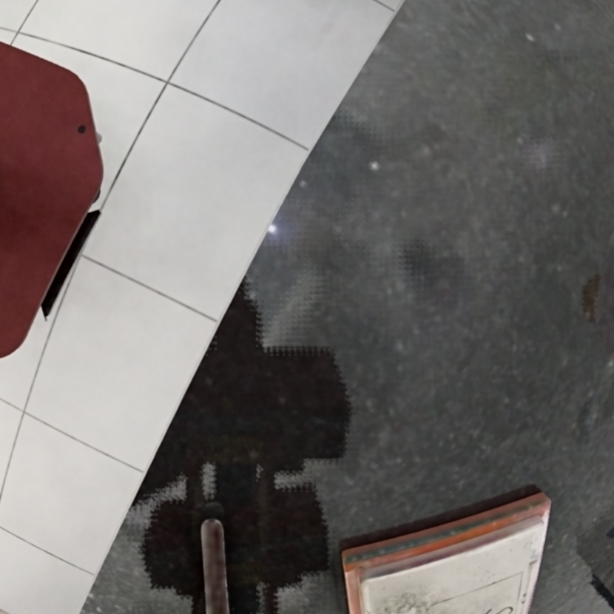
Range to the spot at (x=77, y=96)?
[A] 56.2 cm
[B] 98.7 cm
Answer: [A] 56.2 cm
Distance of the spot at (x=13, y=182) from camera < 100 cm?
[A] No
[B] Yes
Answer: [B] Yes
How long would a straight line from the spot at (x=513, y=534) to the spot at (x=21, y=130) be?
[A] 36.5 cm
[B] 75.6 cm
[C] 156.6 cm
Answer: [B] 75.6 cm
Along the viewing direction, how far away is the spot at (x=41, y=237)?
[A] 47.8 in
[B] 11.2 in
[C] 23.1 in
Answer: [C] 23.1 in
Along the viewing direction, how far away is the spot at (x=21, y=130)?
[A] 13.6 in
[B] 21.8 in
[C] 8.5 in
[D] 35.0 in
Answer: [B] 21.8 in
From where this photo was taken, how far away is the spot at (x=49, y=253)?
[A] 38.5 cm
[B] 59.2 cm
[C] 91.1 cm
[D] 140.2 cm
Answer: [B] 59.2 cm
